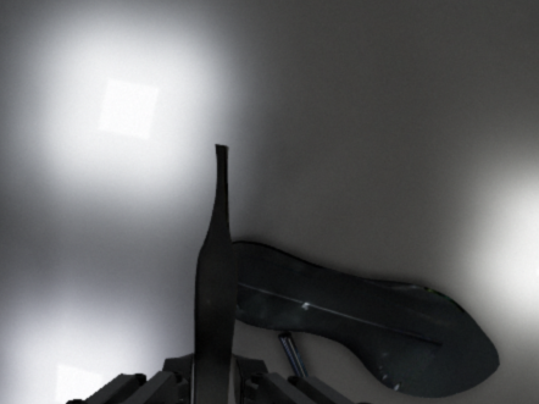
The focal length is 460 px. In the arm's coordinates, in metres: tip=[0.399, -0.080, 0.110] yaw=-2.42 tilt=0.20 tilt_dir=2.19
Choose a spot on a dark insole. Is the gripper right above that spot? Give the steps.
Dark insole: pixel (432, 363)
Going straight down, the gripper lands at: (213, 288)
Gap right in the image ≈ 0.183 m
Gap up in the image ≈ -0.062 m
Image right, in the arm's axes = (cos(yaw), sin(yaw)) = (cos(-2.42), sin(-2.42)) = (-0.751, -0.661)
Image up, in the arm's axes = (-sin(yaw), cos(yaw)) = (0.661, -0.751)
Move = gap right × image right + gap up × image up = 0.183 × (-0.751, -0.661) + (-0.062) × (0.661, -0.751) = (-0.178, -0.074) m
Target = tip + move = (0.399, -0.080) + (-0.178, -0.074) = (0.221, -0.154) m
Length of the move = √((-0.178)² + (-0.074)²) = 0.193 m
Lined up (within 0.02 m)? 0.193 ≥ 0.02, so no
